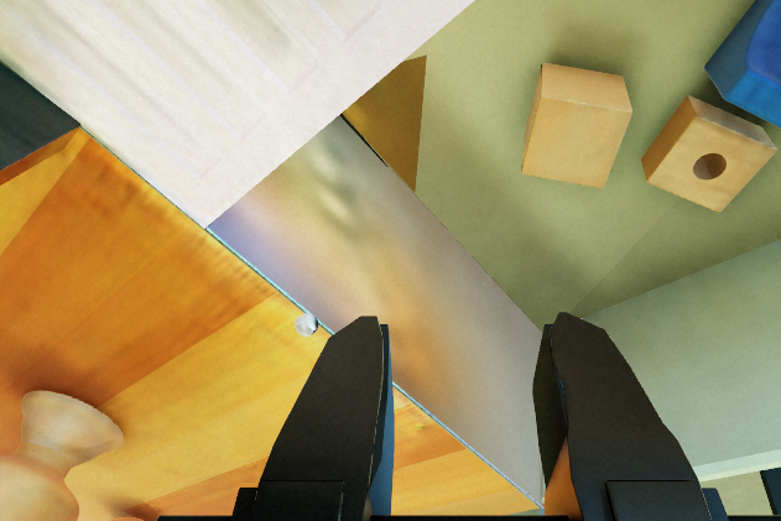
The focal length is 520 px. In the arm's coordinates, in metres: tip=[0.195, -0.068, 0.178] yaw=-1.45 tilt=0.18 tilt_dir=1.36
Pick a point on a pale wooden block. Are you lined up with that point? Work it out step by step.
Pale wooden block: pixel (711, 141)
Going straight down, the gripper lands at: (502, 110)
Error right in the picture: about 0.071 m
Error up in the picture: about 0.002 m
Picture right, in the arm's axes = (cos(yaw), sin(yaw)) = (cos(-1.45), sin(-1.45)) = (0.121, -0.993)
Picture up, in the arm's axes = (-sin(yaw), cos(yaw)) = (0.993, 0.121)
Move = error right * picture right + error up * picture up = 0.071 * (0.121, -0.993) + 0.002 * (0.993, 0.121) = (0.011, -0.070) m
Target = tip + move = (0.195, -0.068) + (0.011, -0.070) = (0.206, -0.138) m
Length of the move = sqrt(0.011^2 + (-0.070)^2) = 0.071 m
Lined up (within 0.02 m)? 0.071 >= 0.02, so no
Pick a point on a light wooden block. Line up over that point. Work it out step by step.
Light wooden block: pixel (578, 126)
Going straight down, the gripper lands at: (502, 110)
Error right in the picture: about 0.025 m
Error up in the picture: about 0.010 m, ignoring height (the point only appears below the landing spot because of the viewpoint)
Picture right, in the arm's axes = (cos(yaw), sin(yaw)) = (cos(-1.45), sin(-1.45)) = (0.121, -0.993)
Picture up, in the arm's axes = (-sin(yaw), cos(yaw)) = (0.993, 0.121)
Move = error right * picture right + error up * picture up = 0.025 * (0.121, -0.993) + 0.010 * (0.993, 0.121) = (0.013, -0.024) m
Target = tip + move = (0.195, -0.068) + (0.013, -0.024) = (0.208, -0.092) m
Length of the move = sqrt(0.013^2 + (-0.024)^2) = 0.027 m
Lined up already (within 0.02 m)? 0.027 >= 0.02, so no
